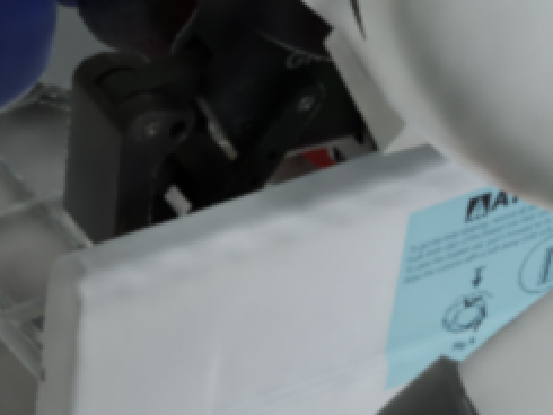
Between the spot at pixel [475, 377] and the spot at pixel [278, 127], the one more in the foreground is the spot at pixel [475, 377].
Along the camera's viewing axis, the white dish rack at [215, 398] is 1.36 m out.
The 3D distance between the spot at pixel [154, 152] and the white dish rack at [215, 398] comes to 0.07 m.
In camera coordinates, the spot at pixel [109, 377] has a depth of 1.33 m.
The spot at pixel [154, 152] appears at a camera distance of 1.35 m.
